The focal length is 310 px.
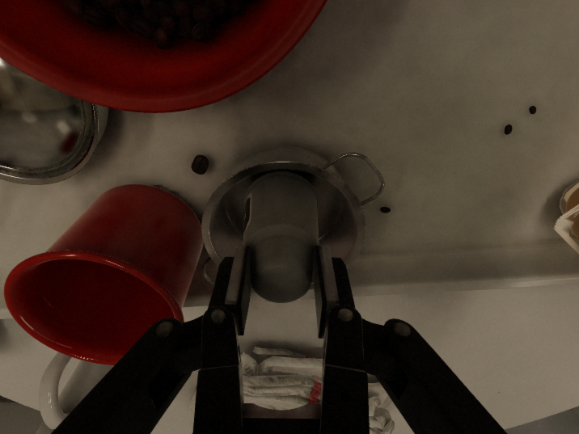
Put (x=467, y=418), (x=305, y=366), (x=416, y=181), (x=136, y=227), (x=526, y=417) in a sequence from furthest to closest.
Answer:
(x=526, y=417) → (x=305, y=366) → (x=416, y=181) → (x=136, y=227) → (x=467, y=418)

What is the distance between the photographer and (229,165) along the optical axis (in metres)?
0.205

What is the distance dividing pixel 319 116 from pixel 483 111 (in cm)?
9.8

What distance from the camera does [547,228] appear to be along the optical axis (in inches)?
9.41

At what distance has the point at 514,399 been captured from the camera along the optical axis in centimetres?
39.5

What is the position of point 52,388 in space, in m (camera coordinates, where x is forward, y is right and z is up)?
(0.232, -0.178, -0.129)

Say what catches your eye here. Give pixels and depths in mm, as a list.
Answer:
- red mug (133, 240): 164 mm
- grey shaker (279, 198): 165 mm

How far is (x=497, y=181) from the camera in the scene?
216mm

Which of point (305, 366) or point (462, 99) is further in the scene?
point (305, 366)

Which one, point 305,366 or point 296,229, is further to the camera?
point 305,366

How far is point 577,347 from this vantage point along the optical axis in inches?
13.16

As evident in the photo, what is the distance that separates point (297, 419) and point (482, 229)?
21.4 centimetres

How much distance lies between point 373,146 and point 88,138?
164 millimetres

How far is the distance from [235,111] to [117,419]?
0.513 feet

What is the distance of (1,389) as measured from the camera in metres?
0.368

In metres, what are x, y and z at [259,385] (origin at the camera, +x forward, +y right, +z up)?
(0.279, -0.027, -0.151)

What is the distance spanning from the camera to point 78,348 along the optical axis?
185 millimetres

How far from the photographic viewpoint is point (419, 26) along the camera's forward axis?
163mm
